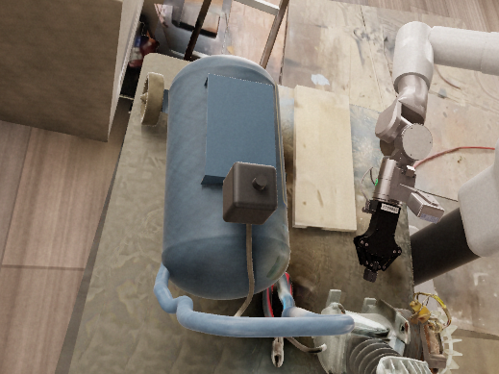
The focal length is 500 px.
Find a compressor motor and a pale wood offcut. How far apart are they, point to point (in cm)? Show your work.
Compressor motor: pixel (411, 357), depth ≈ 95.6 cm
Pale wood offcut: pixel (328, 113), depth ≈ 131.2 cm
Offset in the image plane ≈ 52.1 cm
Depth offset = 131.2 - 95.6 = 35.6 cm
Distance = √(offset in the image plane² + depth offset²) = √(52.1² + 35.6²) = 63.1 cm
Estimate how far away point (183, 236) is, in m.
0.785
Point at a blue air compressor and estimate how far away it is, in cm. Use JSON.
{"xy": [241, 153], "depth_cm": 82.6}
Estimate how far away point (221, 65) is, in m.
0.919
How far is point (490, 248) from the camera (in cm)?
105.6
